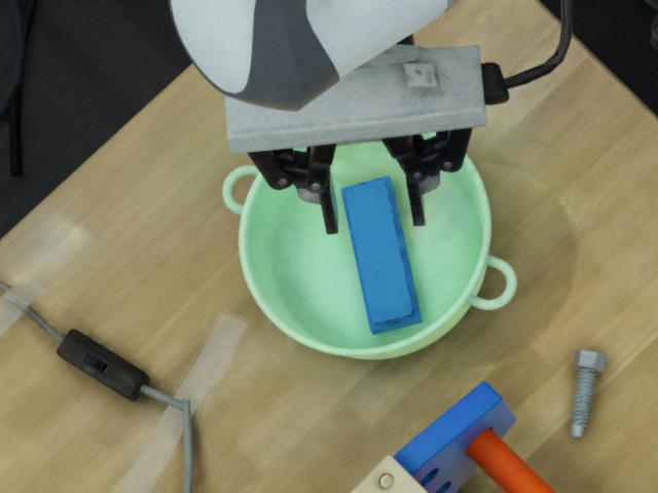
how far away is the lamp cord @ 174,402 from the blue toy block @ 380,294
15 cm
Give the depth of the inline rocker switch @ 78,356 relative to the camera.
163 cm
Straight-line distance, the inline rocker switch @ 78,356 to the toy workbench @ 430,465?
27 cm
